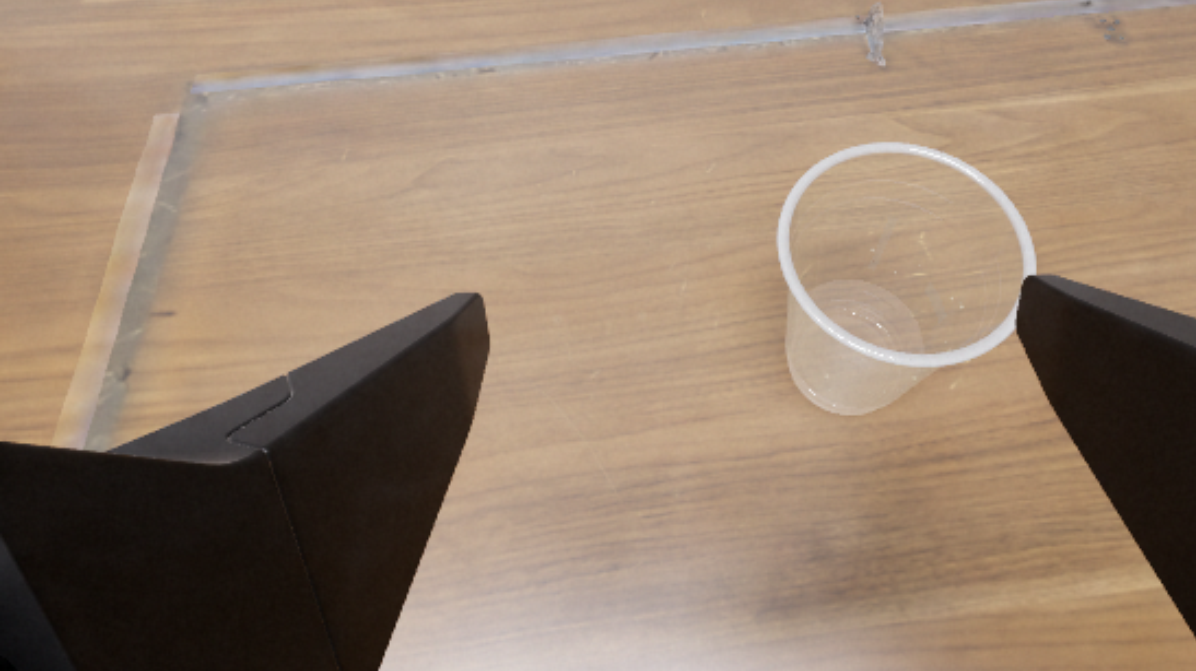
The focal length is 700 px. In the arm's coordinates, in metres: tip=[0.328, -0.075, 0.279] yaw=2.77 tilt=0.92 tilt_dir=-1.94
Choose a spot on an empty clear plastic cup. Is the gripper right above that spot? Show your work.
Empty clear plastic cup: pixel (886, 296)
Spot straight below the gripper: (715, 527)
Gap right in the picture ~ 0.092 m
Gap up in the picture ~ 0.107 m
Picture right, in the arm's axes = (cos(yaw), sin(yaw)) = (cos(2.77), sin(2.77)) = (-0.932, 0.363)
Picture up, in the arm's axes = (-sin(yaw), cos(yaw)) = (-0.363, -0.932)
Move = gap right * picture right + gap up * picture up = 0.092 * (-0.932, 0.363) + 0.107 * (-0.363, -0.932) = (-0.125, -0.066) m
New position = tip + move = (0.328, -0.075) + (-0.125, -0.066) = (0.203, -0.141) m
Distance to move = sqrt((-0.125)**2 + (-0.066)**2) = 0.141 m
Lined up (within 0.02 m)? 0.141 >= 0.02, so no
